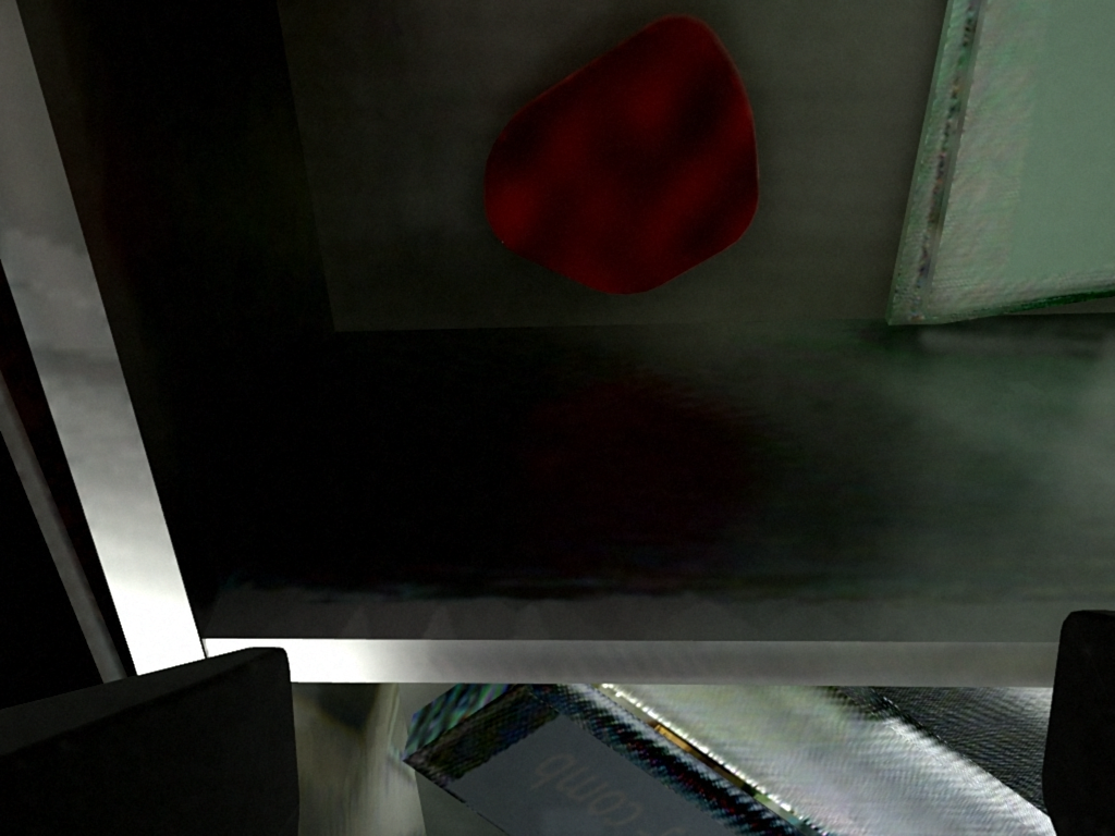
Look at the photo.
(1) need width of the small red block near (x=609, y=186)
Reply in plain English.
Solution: That'd be about 42 millimetres.
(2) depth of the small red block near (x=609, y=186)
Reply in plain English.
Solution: Depth: 170 millimetres.
